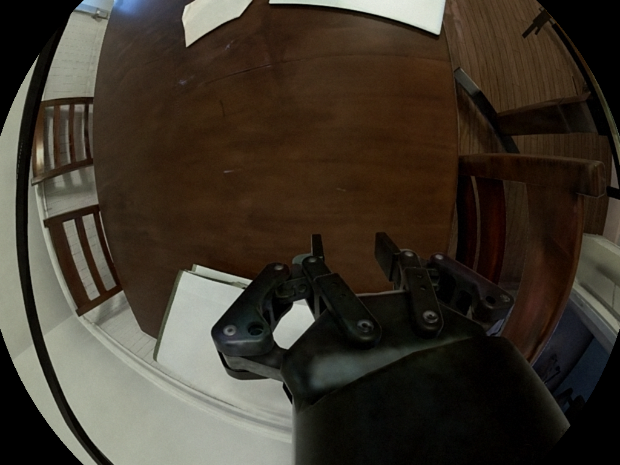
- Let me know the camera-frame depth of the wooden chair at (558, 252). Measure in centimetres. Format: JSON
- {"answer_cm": 14.1}
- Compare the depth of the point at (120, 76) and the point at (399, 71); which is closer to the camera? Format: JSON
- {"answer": "point at (399, 71)"}
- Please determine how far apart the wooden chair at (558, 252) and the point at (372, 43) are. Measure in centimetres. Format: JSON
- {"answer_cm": 38.5}
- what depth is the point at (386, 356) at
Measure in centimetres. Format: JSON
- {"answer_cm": 6.2}
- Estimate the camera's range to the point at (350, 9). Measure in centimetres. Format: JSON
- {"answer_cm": 23.0}
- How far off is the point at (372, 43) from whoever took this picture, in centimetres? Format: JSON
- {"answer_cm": 25.1}
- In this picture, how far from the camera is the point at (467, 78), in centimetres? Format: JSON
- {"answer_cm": 67.3}
